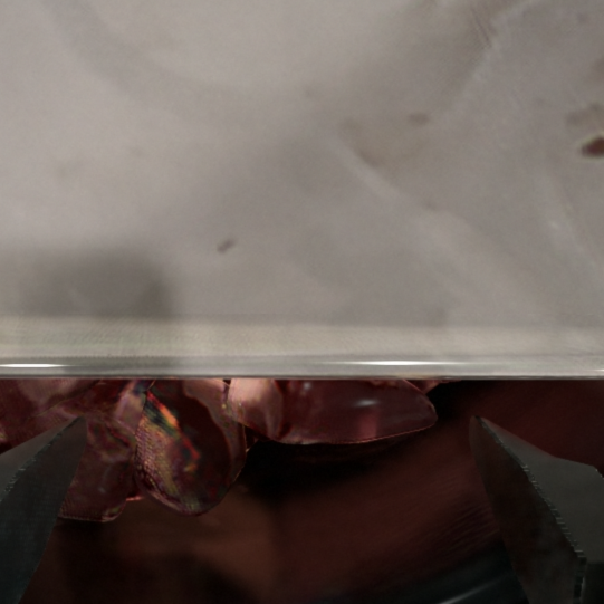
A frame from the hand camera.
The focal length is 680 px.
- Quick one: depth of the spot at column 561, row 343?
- It's roughly 14.5 cm from the lens.
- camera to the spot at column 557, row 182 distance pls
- 15.2 cm, roughly.
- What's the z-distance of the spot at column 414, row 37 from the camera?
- Somewhere near 15.7 cm.
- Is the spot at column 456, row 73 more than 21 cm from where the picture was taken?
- No.
